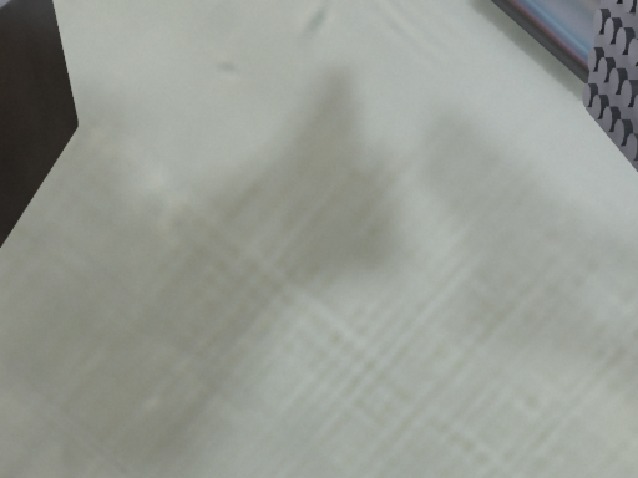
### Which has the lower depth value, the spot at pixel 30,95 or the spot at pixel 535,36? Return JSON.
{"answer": "spot at pixel 30,95"}

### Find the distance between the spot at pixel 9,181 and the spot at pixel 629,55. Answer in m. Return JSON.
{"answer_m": 0.069}

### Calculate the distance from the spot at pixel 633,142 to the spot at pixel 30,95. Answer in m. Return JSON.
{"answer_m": 0.068}

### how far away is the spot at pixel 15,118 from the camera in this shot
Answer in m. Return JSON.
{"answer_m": 0.082}

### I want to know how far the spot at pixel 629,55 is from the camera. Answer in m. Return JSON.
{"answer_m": 0.086}

